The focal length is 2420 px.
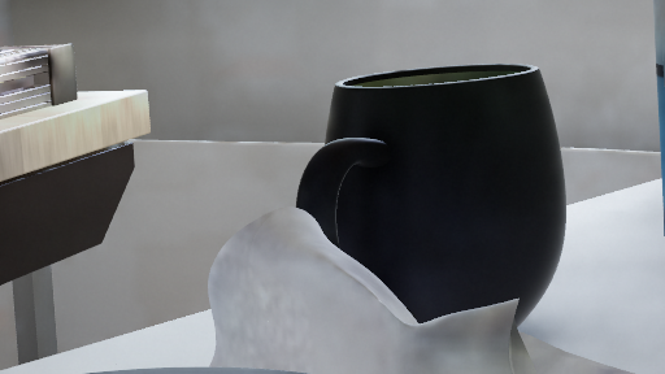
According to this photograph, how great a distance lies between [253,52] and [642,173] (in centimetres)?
45.8

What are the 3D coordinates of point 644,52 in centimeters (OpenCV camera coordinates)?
(27.7, -11.9, 214.0)

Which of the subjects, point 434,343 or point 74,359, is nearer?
point 434,343

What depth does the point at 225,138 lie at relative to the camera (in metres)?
2.450

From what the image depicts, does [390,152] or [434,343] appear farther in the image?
[390,152]

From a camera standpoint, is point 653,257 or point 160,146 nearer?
point 653,257

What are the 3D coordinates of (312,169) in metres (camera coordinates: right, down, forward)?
(-0.008, -0.007, 0.971)

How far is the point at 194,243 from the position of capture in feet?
8.142

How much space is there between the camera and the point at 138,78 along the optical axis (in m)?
2.510

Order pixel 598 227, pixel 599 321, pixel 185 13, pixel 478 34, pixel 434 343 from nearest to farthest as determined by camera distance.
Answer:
pixel 434 343 < pixel 599 321 < pixel 598 227 < pixel 478 34 < pixel 185 13

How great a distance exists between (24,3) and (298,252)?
179.2 centimetres

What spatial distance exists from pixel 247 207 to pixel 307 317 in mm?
1590

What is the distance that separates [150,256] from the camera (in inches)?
99.28

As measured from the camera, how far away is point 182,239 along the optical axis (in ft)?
8.171

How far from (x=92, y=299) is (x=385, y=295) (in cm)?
178.2

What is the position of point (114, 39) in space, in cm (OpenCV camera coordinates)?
(-22.7, -15.4, 252.2)

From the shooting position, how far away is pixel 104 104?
1.540 metres

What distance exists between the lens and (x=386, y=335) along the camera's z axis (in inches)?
31.63

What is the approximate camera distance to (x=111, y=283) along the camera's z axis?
2.561 metres

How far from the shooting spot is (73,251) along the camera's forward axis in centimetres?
150.1

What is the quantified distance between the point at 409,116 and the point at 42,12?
1.640 meters

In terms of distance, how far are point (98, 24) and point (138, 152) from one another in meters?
0.144

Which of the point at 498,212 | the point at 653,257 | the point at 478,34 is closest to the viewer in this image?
the point at 498,212
